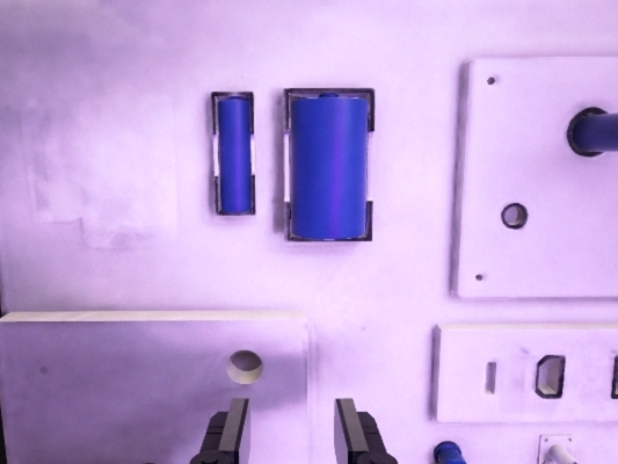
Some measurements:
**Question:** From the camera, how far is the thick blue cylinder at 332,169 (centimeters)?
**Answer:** The thick blue cylinder at 332,169 sits about 19.9 centimeters away.

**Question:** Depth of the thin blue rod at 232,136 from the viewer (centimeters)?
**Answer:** Maybe 21.3 centimeters.

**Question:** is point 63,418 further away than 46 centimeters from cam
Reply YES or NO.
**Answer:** NO

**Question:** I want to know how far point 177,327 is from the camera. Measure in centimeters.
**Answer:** Estimated at 22.8 centimeters.

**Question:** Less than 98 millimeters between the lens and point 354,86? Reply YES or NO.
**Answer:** NO

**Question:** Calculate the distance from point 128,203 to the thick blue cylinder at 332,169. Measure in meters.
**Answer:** That's roughly 0.102 meters.

